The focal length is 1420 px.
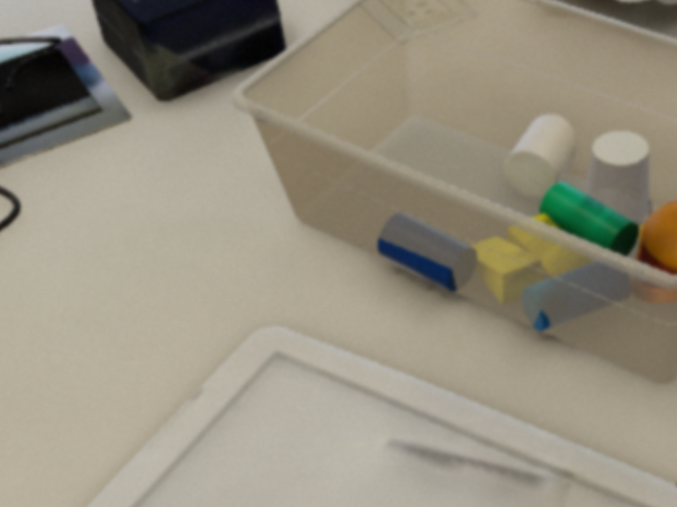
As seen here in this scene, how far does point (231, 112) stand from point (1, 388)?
312mm

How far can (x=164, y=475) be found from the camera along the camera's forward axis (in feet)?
2.679

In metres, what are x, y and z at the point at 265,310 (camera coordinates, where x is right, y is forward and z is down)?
(-0.048, 0.928, 0.037)

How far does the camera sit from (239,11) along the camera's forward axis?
1108 mm

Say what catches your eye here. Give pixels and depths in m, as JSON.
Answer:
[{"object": "white lid", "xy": [316, 453], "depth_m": 0.825}, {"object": "translucent plastic storage bin", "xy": [409, 114], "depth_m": 1.069}]

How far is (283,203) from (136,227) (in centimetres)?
10.6

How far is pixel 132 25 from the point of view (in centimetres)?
108.6

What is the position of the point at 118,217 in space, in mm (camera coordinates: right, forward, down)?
(-158, 1014, -26)

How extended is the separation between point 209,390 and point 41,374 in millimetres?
118

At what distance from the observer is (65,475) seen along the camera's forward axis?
0.834m

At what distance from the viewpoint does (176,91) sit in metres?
1.113

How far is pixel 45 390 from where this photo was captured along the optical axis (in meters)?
0.889

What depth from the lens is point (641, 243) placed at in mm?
925

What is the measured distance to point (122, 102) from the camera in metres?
1.121

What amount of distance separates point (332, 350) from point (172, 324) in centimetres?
11.5
